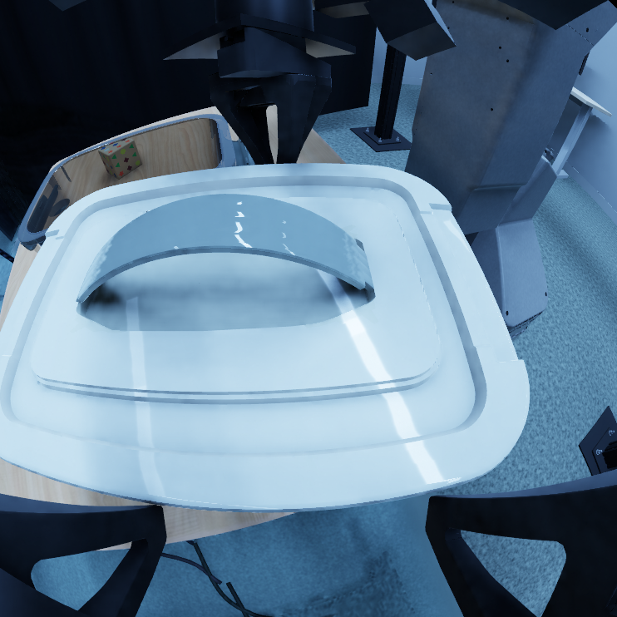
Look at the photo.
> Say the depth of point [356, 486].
Maybe 7.5 cm.
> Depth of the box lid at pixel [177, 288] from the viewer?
Estimated at 11.9 cm.
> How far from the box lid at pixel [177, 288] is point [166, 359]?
About 3.6 cm, straight-line.
